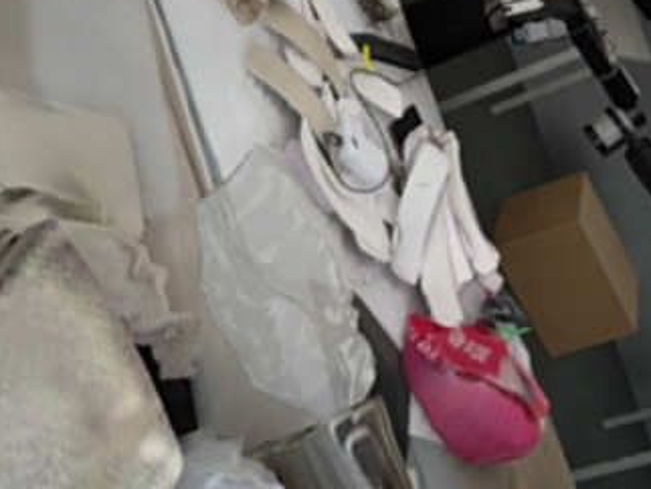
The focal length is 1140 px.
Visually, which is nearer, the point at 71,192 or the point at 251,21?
the point at 71,192

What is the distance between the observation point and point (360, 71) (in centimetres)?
198.9

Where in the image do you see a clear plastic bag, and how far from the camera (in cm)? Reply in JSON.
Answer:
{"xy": [328, 362], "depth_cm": 139.8}

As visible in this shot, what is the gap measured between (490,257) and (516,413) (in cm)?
33.9

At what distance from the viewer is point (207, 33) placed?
5.230ft

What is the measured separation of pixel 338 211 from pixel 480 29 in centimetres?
92.2

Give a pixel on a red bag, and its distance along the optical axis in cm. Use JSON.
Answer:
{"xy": [476, 403], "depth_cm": 176.2}

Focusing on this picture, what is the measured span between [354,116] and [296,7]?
7.84 inches

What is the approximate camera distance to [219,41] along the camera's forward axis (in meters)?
1.616

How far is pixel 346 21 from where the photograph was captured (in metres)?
2.033

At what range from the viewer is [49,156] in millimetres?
1224

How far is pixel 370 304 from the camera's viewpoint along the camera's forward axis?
5.772 ft

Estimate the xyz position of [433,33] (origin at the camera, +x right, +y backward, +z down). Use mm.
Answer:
(239, -2499, -468)

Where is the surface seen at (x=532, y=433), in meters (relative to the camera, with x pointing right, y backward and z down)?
(0.329, -1.789, 0.300)

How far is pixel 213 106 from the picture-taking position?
1.546 meters

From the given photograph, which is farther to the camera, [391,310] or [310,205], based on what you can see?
[391,310]

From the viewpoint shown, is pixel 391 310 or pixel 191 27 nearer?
pixel 191 27

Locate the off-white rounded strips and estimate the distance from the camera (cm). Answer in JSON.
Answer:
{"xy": [457, 201], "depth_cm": 200.3}

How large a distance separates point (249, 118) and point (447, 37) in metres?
0.992

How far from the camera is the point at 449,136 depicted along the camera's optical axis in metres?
1.982
